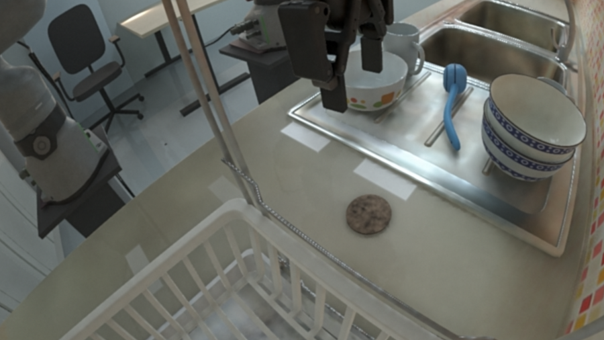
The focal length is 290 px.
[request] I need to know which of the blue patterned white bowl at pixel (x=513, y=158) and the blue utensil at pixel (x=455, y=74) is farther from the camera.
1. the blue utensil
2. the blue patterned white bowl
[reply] 1
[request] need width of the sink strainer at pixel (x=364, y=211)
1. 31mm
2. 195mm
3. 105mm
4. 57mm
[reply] 4
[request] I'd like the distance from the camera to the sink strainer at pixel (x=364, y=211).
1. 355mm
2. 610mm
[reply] 1
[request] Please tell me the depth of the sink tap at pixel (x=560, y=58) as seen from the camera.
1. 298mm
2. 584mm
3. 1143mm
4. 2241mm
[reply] 2
